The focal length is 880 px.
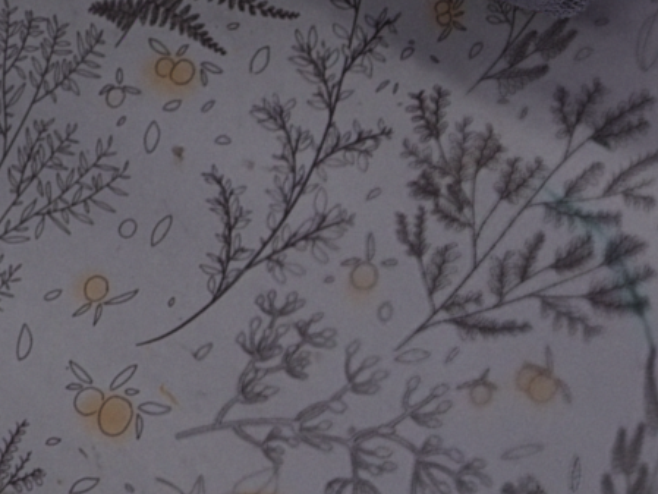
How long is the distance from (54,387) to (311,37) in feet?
0.48

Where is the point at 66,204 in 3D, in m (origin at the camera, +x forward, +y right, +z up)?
(0.303, -0.089, 0.015)

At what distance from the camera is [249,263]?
0.981ft

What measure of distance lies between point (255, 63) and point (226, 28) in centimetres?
1.6

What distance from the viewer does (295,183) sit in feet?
0.98

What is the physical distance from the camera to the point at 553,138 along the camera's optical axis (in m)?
0.29

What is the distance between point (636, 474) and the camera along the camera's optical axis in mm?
290

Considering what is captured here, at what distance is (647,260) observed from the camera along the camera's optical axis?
29.2cm

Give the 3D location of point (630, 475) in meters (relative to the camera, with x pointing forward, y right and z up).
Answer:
(0.290, 0.100, -0.075)

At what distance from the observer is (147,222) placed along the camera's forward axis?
30.1cm

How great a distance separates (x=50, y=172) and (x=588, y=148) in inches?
7.22

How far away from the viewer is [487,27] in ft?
0.97

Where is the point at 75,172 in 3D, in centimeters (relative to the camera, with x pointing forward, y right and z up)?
(30.3, -8.6, 2.6)

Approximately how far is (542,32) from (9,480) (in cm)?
23.3

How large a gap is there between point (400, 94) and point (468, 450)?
12.1cm

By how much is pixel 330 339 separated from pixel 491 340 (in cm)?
5.4

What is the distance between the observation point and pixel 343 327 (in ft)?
0.97

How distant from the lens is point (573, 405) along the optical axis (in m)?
0.29
